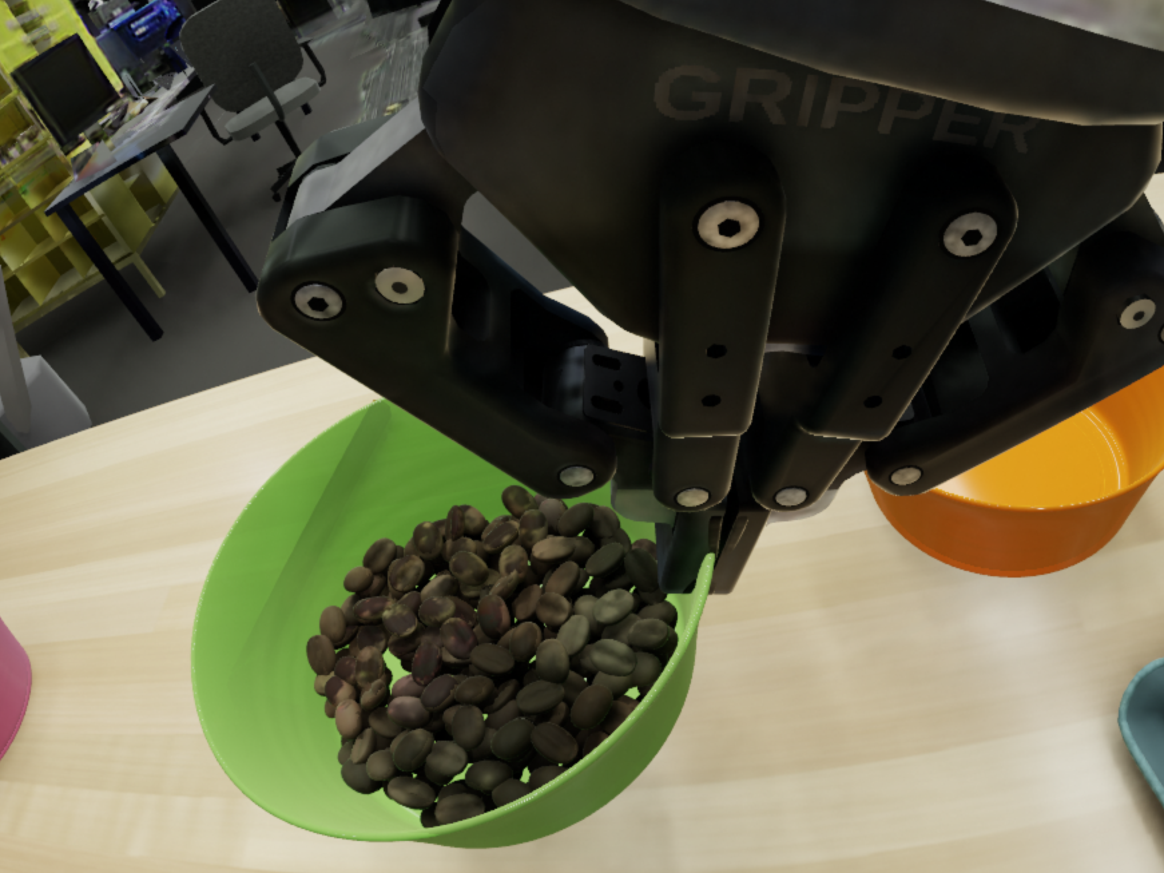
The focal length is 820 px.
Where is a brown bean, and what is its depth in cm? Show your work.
Pixel: (348, 701)
Edges: (324, 710), (392, 677)
Apparent span = √((392 − 324)² + (710 − 677)²) = 76 px
Physical span ≈ 1.9 cm
Depth = focal length × physical span ÷ apparent span = 820 × 1.9 ÷ 76 = 20.5 cm
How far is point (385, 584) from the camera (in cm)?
22.4
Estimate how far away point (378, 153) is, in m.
0.084
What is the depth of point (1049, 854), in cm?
15.9
